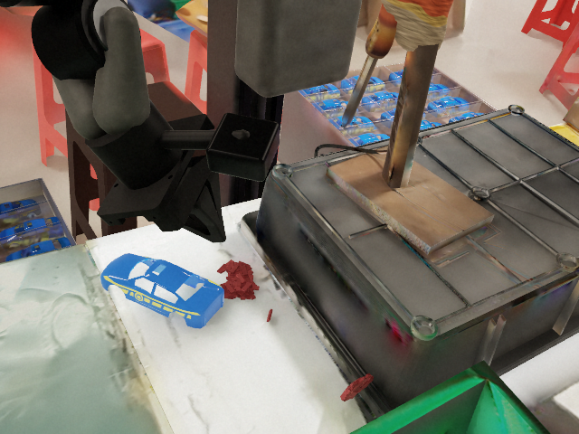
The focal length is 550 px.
What's the camera depth reading for the surface at x=315, y=111? Answer: 1314 millimetres
For this image, determine the depth of the surface at x=406, y=100. Answer: 521 millimetres
Tell me which of the surface at x=358, y=84 and the surface at x=143, y=199 sits nearer to the lens. Answer: The surface at x=143, y=199
